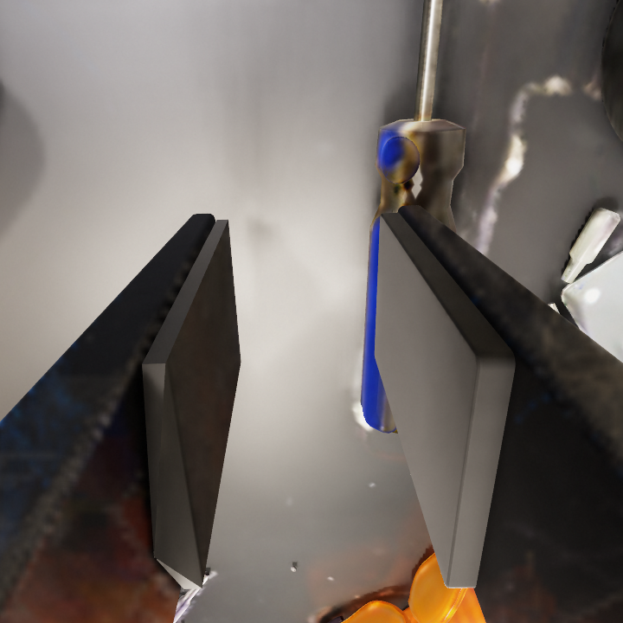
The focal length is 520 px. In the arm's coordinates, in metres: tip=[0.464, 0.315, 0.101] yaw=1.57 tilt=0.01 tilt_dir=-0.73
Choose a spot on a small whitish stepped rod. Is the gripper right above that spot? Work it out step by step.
Small whitish stepped rod: at (601, 230)
Spot straight below the gripper: (304, 240)
Gap right in the image ~ 0.067 m
Gap up in the image ~ 0.001 m
Image right, in the arm's axes = (cos(yaw), sin(yaw)) = (cos(1.57), sin(1.57)) = (0.001, 1.000)
Image up, in the arm's axes = (-sin(yaw), cos(yaw)) = (-1.000, 0.001)
Move = gap right * image right + gap up * image up = 0.067 * (0.001, 1.000) + 0.001 * (-1.000, 0.001) = (-0.001, 0.067) m
New position = tip + move = (0.464, 0.315) + (-0.001, 0.067) = (0.463, 0.382) m
Distance to move = sqrt((-0.001)**2 + 0.067**2) = 0.067 m
Lined up (within 0.02 m)? 0.067 >= 0.02, so no
